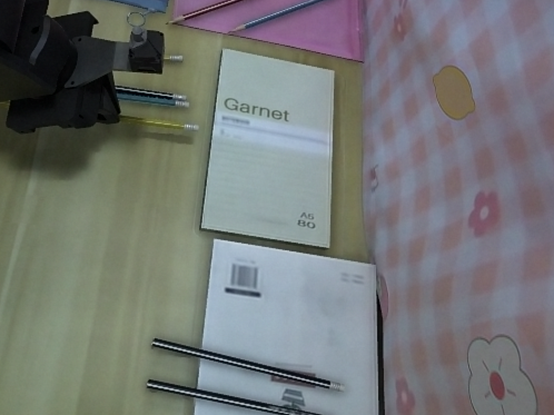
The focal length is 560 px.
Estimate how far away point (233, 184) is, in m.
0.579
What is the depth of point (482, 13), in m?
0.467
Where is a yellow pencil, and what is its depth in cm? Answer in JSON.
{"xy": [189, 127], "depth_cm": 56.6}
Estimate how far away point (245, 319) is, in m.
0.533
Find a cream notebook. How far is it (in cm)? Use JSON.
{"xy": [254, 129], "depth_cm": 60.8}
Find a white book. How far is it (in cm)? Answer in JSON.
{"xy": [255, 290], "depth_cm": 54.6}
